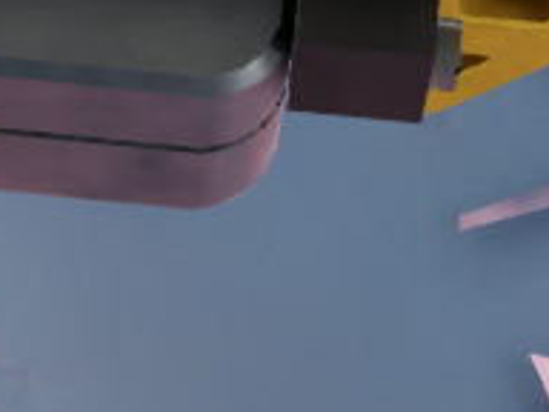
What's the depth to the spot at 255,55 (m)?
About 0.391 m.
What's the depth to the spot at 364,92 (m)?
About 0.396 m.
What's the depth to the spot at 138,184 (m)?
About 0.406 m.
